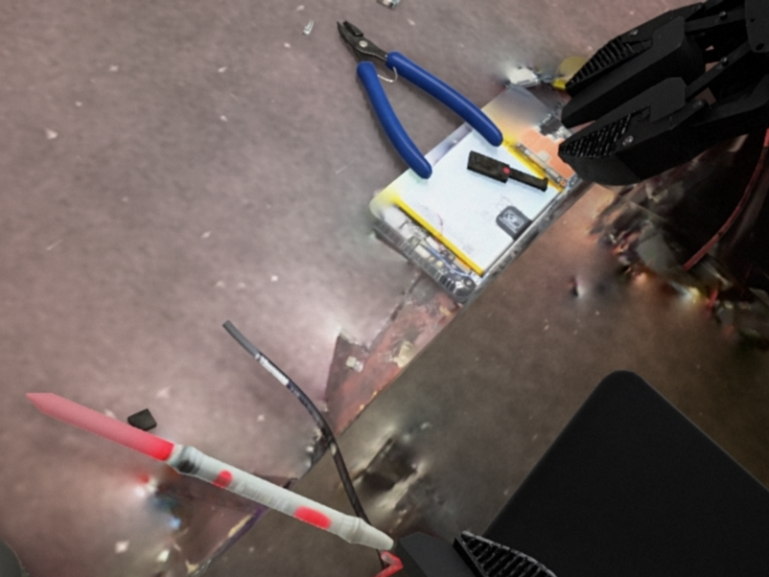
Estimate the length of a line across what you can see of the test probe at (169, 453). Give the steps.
True size ~ 17.4 cm
Opposite edges: (25, 394), (393, 544)
Apparent size = sqrt((393 - 25)**2 + (544 - 394)**2) = 397 px
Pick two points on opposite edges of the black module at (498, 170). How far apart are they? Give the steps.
True size ~ 5.2 cm
Opposite edges: (467, 159), (547, 188)
Apparent size = sqrt((547 - 467)**2 + (188 - 159)**2) = 85 px
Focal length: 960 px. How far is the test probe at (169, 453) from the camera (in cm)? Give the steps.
Distance = focal length * true size / apparent size = 960 * 17.4 / 397 = 42.1 cm
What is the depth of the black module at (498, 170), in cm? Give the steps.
Distance = focal length * true size / apparent size = 960 * 5.2 / 85 = 58.7 cm
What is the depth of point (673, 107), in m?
0.499
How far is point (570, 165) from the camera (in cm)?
55.0
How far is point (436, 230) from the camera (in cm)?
54.7
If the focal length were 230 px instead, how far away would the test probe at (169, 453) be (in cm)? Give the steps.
Distance = focal length * true size / apparent size = 230 * 17.4 / 397 = 10.1 cm
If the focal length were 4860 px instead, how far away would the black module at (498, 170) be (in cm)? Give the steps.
Distance = focal length * true size / apparent size = 4860 * 5.2 / 85 = 297.3 cm
